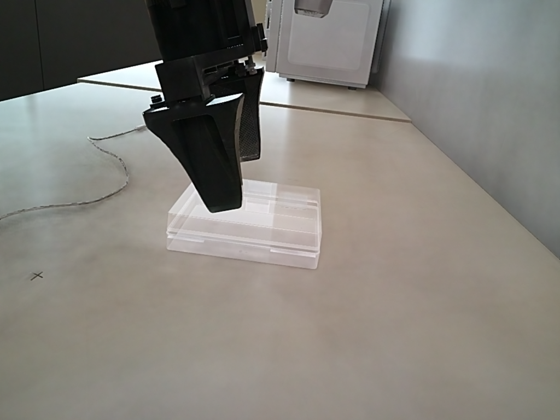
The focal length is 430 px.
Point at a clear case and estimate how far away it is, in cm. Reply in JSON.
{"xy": [251, 233], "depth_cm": 29.4}
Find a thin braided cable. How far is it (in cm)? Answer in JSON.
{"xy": [140, 128], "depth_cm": 59.2}
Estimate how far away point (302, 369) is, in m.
0.214
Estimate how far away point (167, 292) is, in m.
0.260
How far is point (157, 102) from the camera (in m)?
0.239
